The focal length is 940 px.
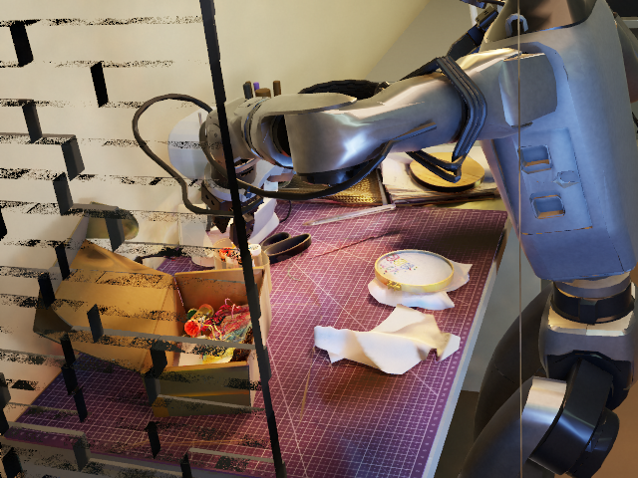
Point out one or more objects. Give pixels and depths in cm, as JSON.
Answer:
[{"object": "black handled scissors", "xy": [270, 244], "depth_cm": 132.2}, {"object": "embroidery hoop", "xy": [412, 267], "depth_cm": 119.8}]

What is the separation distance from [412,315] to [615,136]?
322 mm

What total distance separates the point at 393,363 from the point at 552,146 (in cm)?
29.3

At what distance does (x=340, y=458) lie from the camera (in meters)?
0.913

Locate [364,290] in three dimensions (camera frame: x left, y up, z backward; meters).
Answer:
(-0.058, -0.065, -1.192)

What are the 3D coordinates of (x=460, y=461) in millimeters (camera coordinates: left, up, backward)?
(-297, -469, -1977)

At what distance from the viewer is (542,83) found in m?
0.873

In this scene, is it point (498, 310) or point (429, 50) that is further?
point (429, 50)

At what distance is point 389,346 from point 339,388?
0.263ft

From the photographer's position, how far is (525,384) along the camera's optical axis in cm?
107.2

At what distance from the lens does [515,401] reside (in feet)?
3.478

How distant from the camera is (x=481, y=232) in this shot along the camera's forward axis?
4.256ft

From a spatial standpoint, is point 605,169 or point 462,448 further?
point 462,448

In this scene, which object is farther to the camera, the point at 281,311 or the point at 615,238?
the point at 281,311

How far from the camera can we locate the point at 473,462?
1.093 meters

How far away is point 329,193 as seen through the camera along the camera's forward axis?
781 millimetres

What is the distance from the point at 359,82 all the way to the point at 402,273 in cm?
51.2

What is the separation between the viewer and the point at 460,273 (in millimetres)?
1196
